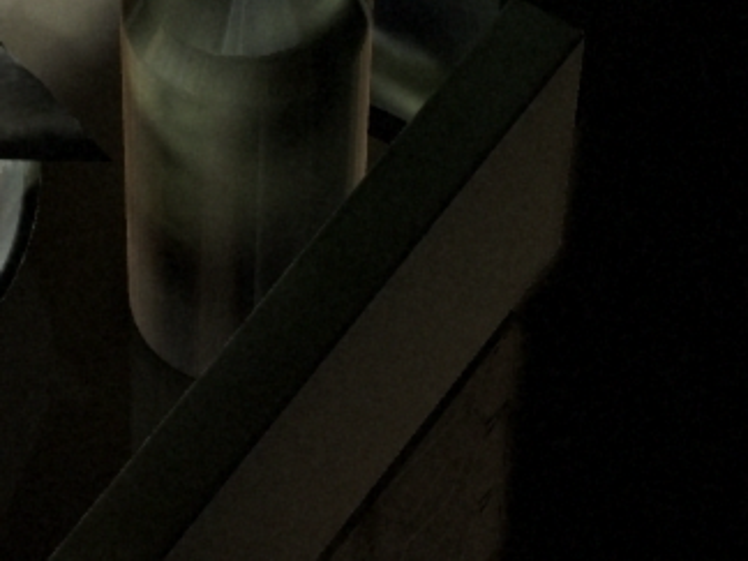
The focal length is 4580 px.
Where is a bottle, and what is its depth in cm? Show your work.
Position in the image: (252, 188)
Opposite edges: (120, 13), (371, 13)
Apparent size = 371 − 120 = 251 px
Real size ≈ 6.3 cm
Distance = focal length × real size ÷ apparent size = 4580 × 6.3 ÷ 251 = 115.0 cm
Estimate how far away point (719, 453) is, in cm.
175.3
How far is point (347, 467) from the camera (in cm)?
121.1
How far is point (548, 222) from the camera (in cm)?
126.9
